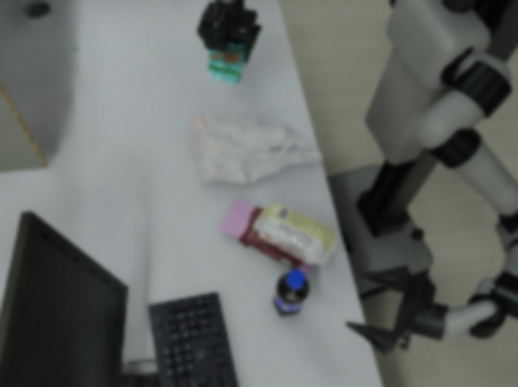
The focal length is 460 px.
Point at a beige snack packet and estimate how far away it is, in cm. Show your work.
Pixel: (308, 238)
Opposite edges: (261, 213), (332, 253)
Apparent size = √((332 − 261)² + (253 − 213)²) = 81 px
Actual size ≈ 16.6 cm
Distance = focal length × actual size / apparent size = 460 × 16.6 / 81 = 94.3 cm
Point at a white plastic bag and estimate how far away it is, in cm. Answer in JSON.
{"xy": [234, 146], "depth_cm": 104.3}
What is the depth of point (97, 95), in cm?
111.8
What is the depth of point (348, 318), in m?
0.937
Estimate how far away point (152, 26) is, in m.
1.245
